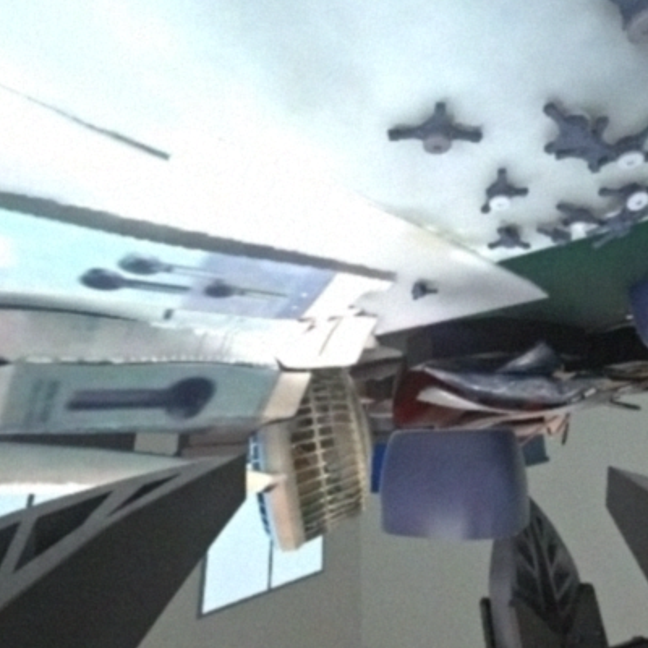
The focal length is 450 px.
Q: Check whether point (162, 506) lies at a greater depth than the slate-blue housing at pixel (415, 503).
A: no
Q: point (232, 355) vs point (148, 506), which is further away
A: point (232, 355)
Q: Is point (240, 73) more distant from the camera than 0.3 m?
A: no
